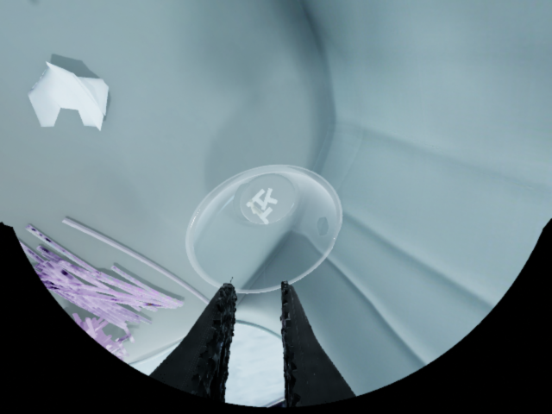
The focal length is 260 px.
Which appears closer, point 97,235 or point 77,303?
point 97,235

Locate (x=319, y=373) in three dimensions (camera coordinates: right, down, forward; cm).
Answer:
(1.1, 4.2, 6.5)

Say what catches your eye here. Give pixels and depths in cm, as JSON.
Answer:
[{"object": "long thin rod", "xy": [147, 262], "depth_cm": 21.6}, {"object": "clear bowl", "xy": [215, 229], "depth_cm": 19.4}, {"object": "white paper scrap", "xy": [63, 84], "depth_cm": 13.4}]

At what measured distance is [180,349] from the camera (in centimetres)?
7.3

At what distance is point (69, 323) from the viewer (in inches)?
0.53

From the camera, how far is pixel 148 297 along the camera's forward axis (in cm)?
23.5

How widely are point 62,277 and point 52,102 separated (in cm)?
13.1

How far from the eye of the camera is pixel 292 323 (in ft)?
0.27

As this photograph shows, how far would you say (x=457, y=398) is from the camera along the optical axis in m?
0.01

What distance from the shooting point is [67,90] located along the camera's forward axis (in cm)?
13.6

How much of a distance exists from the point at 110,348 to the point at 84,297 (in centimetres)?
6.8

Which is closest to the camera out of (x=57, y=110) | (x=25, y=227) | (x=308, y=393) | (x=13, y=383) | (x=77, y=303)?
(x=13, y=383)

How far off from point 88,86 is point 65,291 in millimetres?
161

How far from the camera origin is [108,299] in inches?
8.55

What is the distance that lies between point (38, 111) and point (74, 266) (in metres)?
0.12

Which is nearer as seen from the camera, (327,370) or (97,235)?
(327,370)

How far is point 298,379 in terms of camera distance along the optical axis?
6.3 cm

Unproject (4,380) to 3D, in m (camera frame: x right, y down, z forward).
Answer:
(-0.012, 0.008, 0.012)
